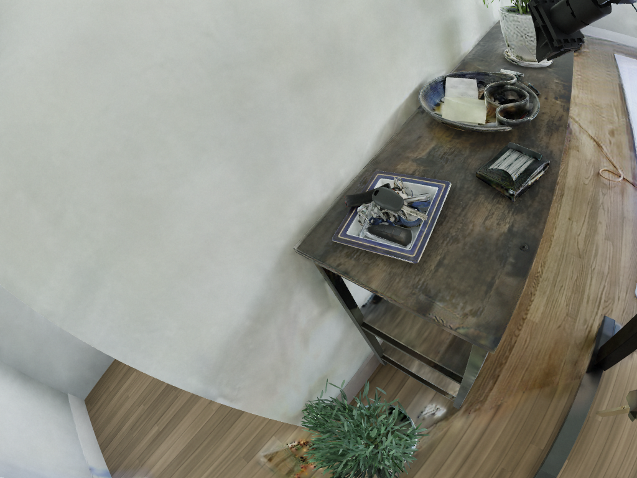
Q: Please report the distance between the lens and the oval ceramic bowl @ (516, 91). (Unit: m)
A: 0.530 metres
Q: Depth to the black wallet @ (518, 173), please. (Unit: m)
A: 0.411 metres
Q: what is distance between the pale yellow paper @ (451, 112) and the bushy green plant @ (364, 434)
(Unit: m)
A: 0.734 metres
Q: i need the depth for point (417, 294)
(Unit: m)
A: 0.389 metres
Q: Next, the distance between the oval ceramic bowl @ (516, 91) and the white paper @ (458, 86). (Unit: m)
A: 0.146 metres
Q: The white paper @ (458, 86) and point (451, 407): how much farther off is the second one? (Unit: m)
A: 0.238 metres
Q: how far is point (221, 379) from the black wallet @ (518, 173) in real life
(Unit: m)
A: 0.636 metres
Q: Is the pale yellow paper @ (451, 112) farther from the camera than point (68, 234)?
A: yes
